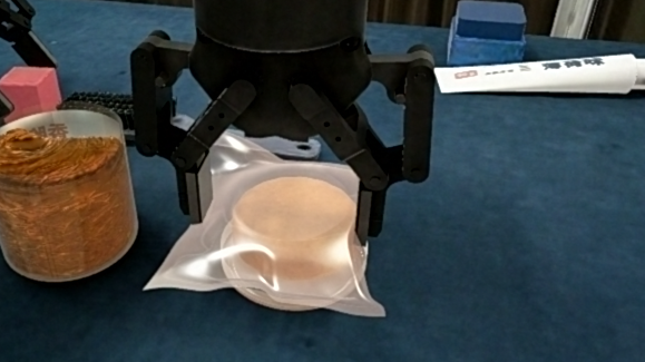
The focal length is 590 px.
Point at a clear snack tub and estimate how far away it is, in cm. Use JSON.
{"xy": [58, 225], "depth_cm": 30.6}
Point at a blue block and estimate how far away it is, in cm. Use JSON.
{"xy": [488, 35], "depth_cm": 54.3}
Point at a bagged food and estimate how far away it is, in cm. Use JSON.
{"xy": [253, 216], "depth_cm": 30.6}
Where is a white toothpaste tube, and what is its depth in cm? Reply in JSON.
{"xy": [623, 78], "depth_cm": 49.5}
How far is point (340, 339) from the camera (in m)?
0.293
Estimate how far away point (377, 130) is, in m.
0.468
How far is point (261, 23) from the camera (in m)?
0.223
